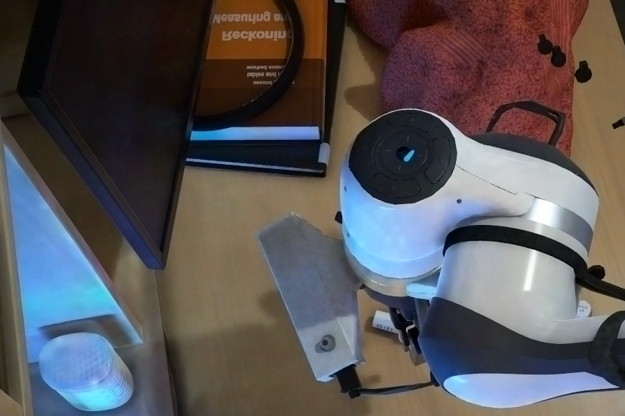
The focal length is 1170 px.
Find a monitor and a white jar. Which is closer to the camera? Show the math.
Monitor: at (109, 123), depth ≈ 88.6 cm
White jar: at (100, 397), depth ≈ 109.3 cm
Comparison: 88.6 < 109.3
Closer: monitor
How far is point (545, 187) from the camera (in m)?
0.779
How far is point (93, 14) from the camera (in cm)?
83.9
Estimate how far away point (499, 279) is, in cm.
75.8
